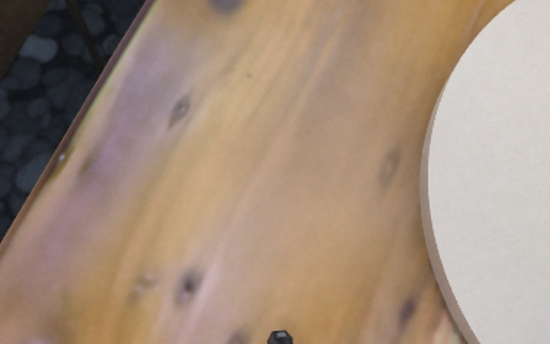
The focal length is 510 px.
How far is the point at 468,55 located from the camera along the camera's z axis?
20.2cm

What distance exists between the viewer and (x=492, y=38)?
20.5 centimetres

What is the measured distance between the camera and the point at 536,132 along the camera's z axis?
7.55 inches

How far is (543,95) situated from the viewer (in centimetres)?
19.7

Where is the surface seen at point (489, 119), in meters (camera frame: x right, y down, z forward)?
(0.081, -0.019, 0.194)

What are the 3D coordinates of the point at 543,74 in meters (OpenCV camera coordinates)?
(0.104, -0.037, 0.199)

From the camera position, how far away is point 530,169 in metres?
0.19

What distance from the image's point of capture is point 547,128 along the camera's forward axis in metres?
0.19

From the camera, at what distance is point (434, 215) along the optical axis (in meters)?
0.18

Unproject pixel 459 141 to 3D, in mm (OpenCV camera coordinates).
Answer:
(69, -11, 191)

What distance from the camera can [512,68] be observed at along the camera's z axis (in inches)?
7.89

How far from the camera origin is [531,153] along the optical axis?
189 millimetres
